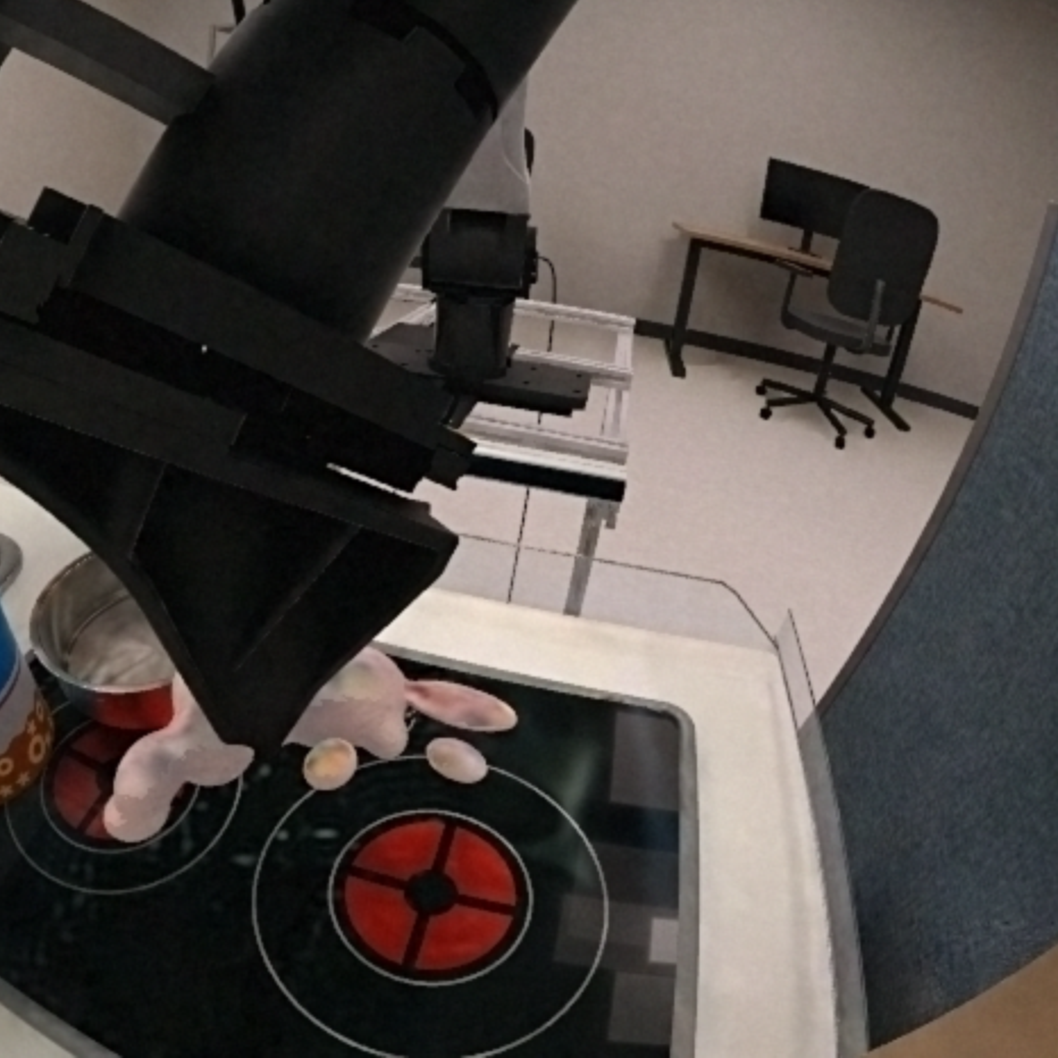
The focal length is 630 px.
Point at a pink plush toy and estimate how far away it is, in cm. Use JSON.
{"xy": [339, 711], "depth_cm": 14.9}
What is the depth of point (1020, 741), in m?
0.217
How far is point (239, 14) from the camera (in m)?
0.438
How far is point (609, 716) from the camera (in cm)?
23.1
